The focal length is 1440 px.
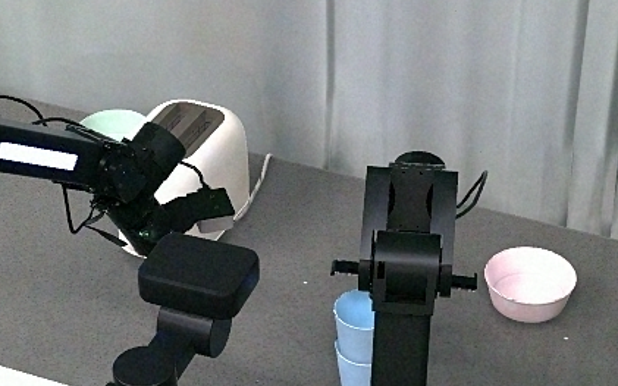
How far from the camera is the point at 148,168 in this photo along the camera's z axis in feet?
5.378

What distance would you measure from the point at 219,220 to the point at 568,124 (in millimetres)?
621

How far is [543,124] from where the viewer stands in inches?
82.35

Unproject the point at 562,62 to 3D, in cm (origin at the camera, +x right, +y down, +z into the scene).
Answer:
(35.1, -18.1, 202.3)

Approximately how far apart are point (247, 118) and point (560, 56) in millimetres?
556

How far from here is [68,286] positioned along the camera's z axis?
2.048 metres

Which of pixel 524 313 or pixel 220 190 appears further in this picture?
pixel 524 313

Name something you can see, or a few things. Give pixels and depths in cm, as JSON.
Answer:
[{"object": "pink bowl", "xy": [529, 286], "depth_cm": 203.0}]

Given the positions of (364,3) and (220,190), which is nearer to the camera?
(220,190)

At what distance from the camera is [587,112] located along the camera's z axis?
2.049m

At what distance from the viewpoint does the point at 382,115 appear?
2.202 meters

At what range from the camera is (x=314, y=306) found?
6.591 ft

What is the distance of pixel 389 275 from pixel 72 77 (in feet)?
4.096

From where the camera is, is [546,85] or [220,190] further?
[546,85]

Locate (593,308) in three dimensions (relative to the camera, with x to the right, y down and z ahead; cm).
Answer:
(38.9, 15.9, 199.8)

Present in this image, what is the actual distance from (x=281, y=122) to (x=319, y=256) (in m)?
0.305

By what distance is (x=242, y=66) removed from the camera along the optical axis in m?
2.292

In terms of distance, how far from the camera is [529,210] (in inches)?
86.21
